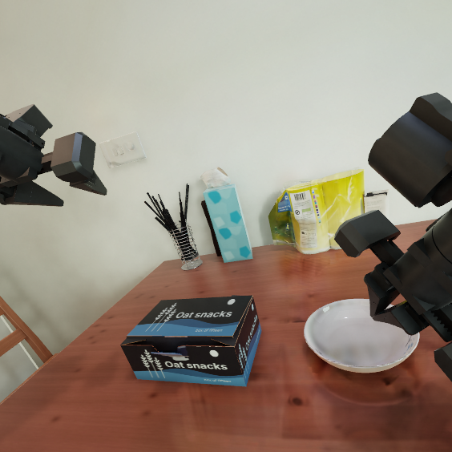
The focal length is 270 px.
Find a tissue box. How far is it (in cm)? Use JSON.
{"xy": [232, 245], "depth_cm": 93.6}
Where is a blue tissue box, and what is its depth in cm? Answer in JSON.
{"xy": [225, 195], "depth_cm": 86.6}
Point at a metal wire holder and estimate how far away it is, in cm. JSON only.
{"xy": [196, 262], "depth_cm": 103.3}
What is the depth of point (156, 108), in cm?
92.1
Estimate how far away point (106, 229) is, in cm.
117.5
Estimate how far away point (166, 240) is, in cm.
113.4
